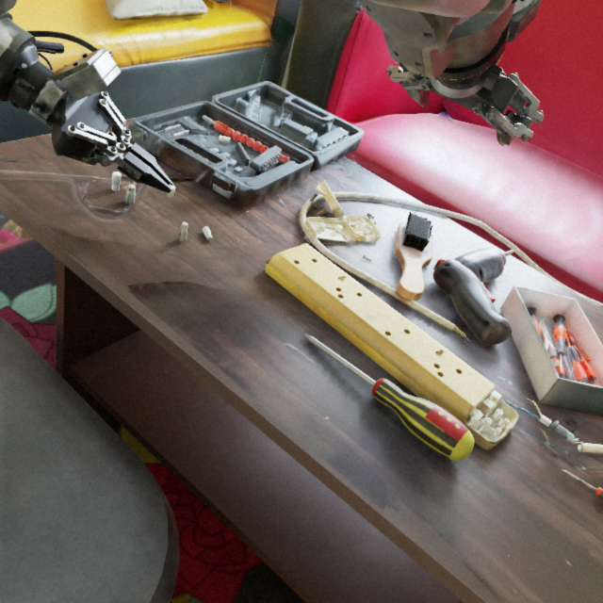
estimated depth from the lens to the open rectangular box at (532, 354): 64.5 centimetres
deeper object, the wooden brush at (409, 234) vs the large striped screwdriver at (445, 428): the wooden brush
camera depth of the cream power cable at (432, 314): 67.2 centimetres
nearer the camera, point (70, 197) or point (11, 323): point (70, 197)
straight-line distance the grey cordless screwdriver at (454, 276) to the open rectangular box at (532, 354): 12.7 centimetres
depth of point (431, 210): 88.6 centimetres
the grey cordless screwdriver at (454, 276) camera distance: 70.1 centimetres
